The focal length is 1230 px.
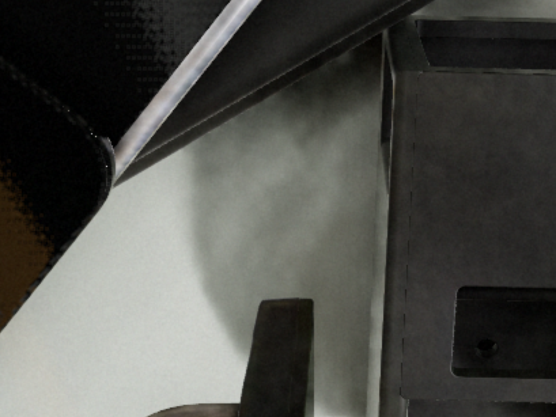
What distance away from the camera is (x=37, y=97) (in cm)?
18.0

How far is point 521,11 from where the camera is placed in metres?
0.214

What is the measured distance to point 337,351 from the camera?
9.33 inches

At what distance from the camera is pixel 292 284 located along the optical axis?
233 mm

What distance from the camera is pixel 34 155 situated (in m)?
0.184

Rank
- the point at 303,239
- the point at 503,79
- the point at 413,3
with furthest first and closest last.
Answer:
the point at 303,239, the point at 413,3, the point at 503,79

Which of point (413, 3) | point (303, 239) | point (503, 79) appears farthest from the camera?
point (303, 239)

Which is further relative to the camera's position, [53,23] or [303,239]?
[303,239]

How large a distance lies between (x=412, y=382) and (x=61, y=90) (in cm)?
6.9

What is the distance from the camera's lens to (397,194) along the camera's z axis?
17.8cm

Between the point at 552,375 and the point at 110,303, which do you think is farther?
the point at 110,303

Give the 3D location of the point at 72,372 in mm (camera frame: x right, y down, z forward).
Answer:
(-40, 32, 241)

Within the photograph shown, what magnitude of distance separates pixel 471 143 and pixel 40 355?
105mm

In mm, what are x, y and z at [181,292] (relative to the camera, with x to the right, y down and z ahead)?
(-18, 16, 234)

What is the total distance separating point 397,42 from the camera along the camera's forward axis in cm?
19.1

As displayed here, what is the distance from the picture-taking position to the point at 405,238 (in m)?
0.180

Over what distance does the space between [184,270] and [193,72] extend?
0.061 meters

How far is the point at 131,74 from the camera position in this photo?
0.183 m

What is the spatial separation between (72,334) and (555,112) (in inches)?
4.28

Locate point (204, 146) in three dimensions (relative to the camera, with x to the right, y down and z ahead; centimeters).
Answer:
(-1.3, -1.1, 22.5)

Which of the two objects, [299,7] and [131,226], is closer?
[299,7]

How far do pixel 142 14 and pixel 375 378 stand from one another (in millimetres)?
70

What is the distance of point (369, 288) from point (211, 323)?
31 mm
